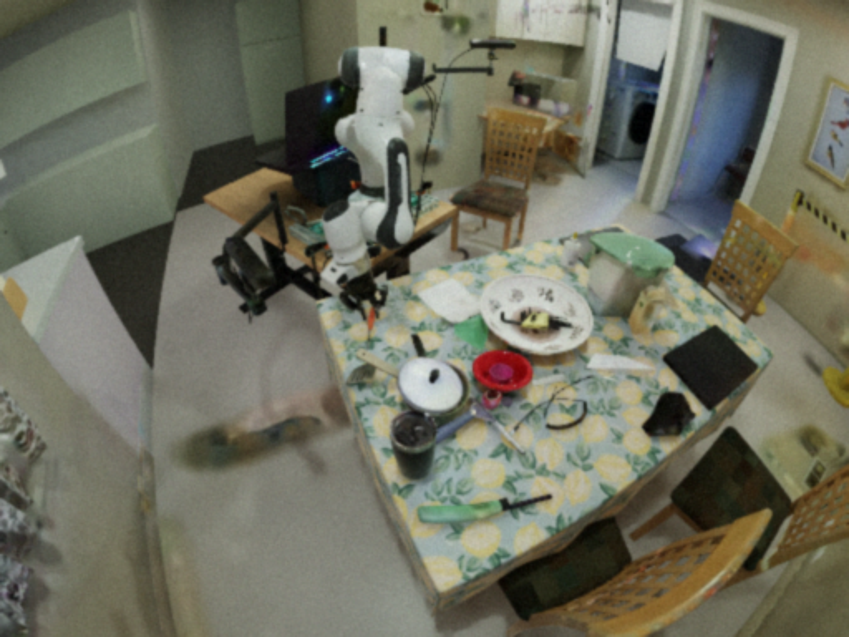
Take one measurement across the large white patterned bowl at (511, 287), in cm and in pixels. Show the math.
Actual span ~ 33.0 cm
Edges: (482, 292), (588, 335)
Span in the image = sqrt((588 - 482)**2 + (335 - 292)**2) = 114 px
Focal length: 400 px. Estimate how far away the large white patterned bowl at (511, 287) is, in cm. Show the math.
Distance from the camera = focal length * actual span / span in the image = 400 * 33.0 / 114 = 115.8 cm
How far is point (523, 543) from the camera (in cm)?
68.7
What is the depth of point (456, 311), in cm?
116.9
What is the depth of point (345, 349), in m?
1.072
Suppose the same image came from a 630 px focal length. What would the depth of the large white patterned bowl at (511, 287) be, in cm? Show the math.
Distance from the camera = focal length * actual span / span in the image = 630 * 33.0 / 114 = 182.4 cm
